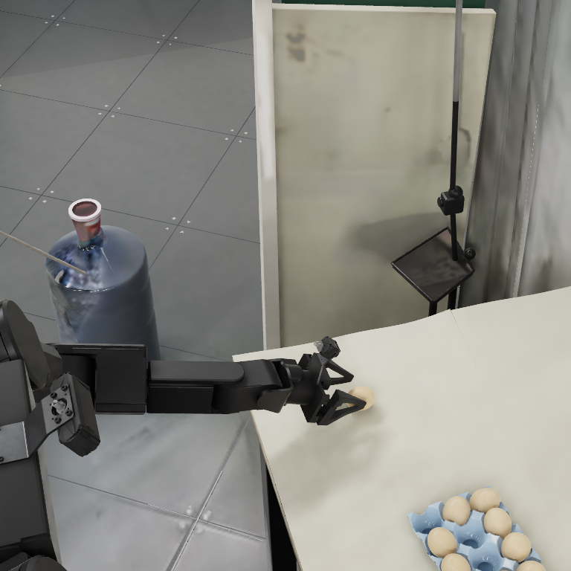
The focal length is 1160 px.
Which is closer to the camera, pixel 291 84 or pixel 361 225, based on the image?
pixel 291 84

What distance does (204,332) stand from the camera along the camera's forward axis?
3.201 metres

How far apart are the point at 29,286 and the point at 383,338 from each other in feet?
5.149

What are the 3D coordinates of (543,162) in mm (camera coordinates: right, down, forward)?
(541, -259, 2435)

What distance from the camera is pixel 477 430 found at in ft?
6.316

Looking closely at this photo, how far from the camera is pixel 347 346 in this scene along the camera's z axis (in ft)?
6.799

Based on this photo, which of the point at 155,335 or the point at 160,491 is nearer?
the point at 160,491

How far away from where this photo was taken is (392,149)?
2.639 metres

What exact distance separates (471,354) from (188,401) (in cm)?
54.1

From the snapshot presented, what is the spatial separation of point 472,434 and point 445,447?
5.4 cm

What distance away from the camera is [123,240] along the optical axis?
286.6 cm

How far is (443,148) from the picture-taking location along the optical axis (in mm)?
2628

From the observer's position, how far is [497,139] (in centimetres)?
241.0

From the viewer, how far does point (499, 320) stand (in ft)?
6.916

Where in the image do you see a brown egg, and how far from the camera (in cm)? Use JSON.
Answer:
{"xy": [458, 506], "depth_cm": 175.2}

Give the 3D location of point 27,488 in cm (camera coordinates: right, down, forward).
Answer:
(-27.1, 21.3, 121.8)

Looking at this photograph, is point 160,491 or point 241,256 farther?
point 241,256

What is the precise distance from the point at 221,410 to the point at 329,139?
98.0 centimetres
